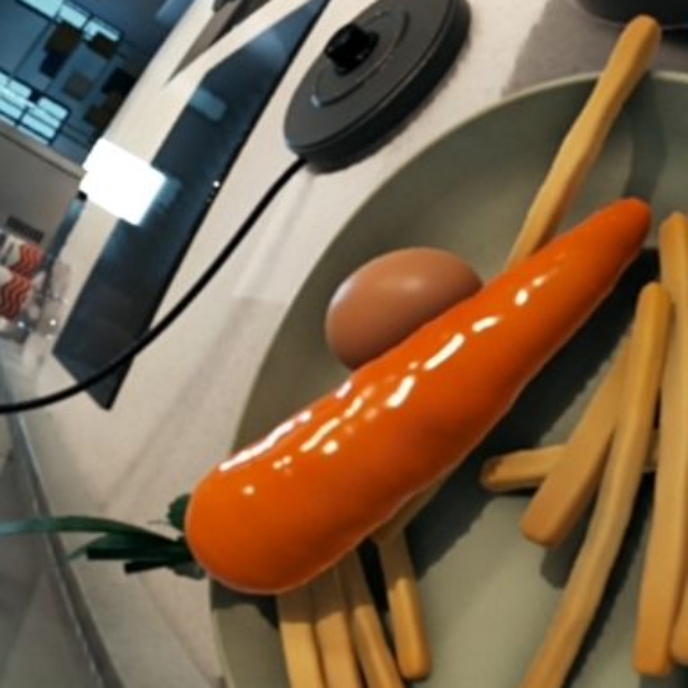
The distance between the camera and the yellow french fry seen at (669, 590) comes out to 3.2 inches.
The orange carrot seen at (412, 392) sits 5.0 inches from the camera.
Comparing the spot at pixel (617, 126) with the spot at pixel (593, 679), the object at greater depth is the spot at pixel (617, 126).
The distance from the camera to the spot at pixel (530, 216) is 5.6 inches.
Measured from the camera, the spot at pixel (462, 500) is 5.8 inches away.
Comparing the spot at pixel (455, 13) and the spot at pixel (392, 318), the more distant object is the spot at pixel (455, 13).
